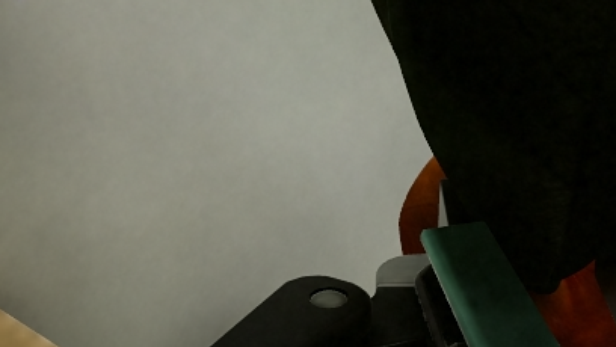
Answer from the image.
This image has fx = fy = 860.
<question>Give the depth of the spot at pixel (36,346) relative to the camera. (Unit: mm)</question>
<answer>205 millimetres.</answer>
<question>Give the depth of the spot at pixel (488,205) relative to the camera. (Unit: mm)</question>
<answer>138 millimetres.</answer>
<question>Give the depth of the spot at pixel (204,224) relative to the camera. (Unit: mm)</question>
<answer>280 millimetres.</answer>
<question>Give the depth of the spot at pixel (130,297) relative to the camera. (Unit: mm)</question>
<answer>268 millimetres.</answer>
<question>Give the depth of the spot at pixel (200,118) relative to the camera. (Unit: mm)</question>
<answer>264 millimetres.</answer>
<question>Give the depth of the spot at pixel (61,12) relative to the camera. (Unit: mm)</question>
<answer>221 millimetres.</answer>
